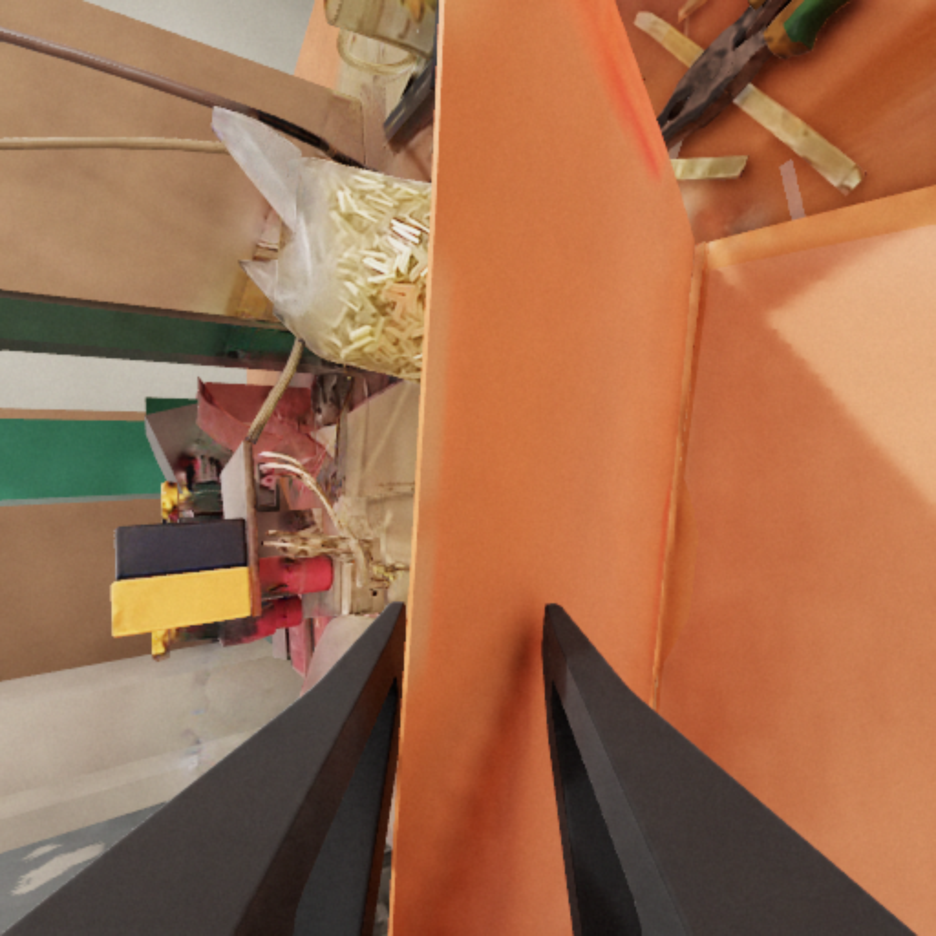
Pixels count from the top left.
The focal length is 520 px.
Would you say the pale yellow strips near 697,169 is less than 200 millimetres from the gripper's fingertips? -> no
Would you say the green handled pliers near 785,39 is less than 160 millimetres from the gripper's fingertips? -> no
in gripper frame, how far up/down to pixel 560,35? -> 105 millimetres up
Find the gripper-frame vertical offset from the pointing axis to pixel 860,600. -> 63 millimetres down
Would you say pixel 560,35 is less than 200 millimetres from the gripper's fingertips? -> yes
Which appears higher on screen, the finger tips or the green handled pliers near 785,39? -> the green handled pliers near 785,39
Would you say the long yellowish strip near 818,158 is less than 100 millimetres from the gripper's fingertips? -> no
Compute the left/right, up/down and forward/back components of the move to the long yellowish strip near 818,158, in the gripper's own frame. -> 146 millimetres right / 95 millimetres up / 183 millimetres forward
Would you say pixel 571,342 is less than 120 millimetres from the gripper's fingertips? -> yes
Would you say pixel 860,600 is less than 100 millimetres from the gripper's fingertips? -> no
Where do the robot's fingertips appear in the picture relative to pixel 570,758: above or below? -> above
